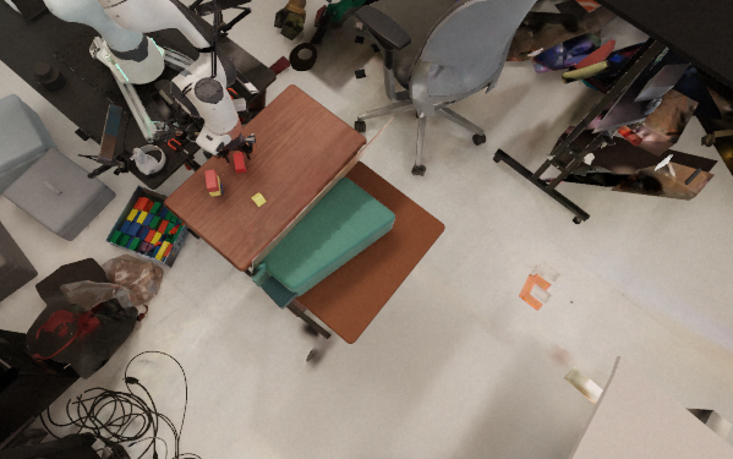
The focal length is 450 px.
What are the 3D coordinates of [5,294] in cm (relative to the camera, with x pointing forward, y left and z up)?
(196.7, 158.2, -28.5)

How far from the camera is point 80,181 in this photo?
2041 mm

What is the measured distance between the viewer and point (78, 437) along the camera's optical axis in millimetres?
1751

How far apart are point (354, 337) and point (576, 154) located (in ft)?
4.138

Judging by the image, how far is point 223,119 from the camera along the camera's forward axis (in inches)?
45.22

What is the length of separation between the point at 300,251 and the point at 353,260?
226 mm

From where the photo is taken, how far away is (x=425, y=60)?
1633 mm

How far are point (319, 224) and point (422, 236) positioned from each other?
0.379m

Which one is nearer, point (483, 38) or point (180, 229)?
point (483, 38)

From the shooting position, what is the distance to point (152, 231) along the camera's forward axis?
2.105 m

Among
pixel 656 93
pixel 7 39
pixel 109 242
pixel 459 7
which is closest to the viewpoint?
pixel 459 7

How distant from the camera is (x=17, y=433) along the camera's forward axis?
1.613m

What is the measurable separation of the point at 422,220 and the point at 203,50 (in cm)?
86.4

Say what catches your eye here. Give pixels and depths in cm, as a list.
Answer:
- teal box [304,268]: 133.4 cm
- grey chair [432,32]: 149.8 cm
- hand controller [141,162]: 141.1 cm

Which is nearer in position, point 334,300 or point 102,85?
point 334,300

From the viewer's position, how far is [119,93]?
1.554 metres

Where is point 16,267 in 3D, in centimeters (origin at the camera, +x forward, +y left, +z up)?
(189.9, 148.1, -16.1)

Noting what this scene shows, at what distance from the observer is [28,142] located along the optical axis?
204.8cm
